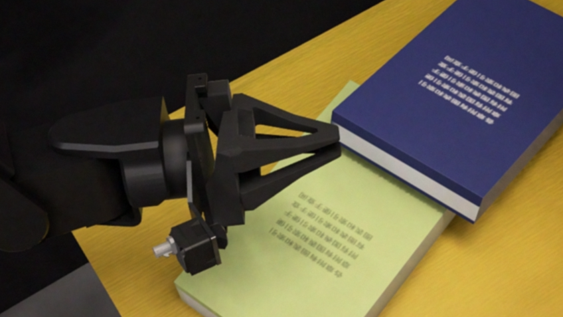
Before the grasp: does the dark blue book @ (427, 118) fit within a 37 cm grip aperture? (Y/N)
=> Y.
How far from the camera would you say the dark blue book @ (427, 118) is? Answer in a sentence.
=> The dark blue book @ (427, 118) is at a depth of 83.4 cm.
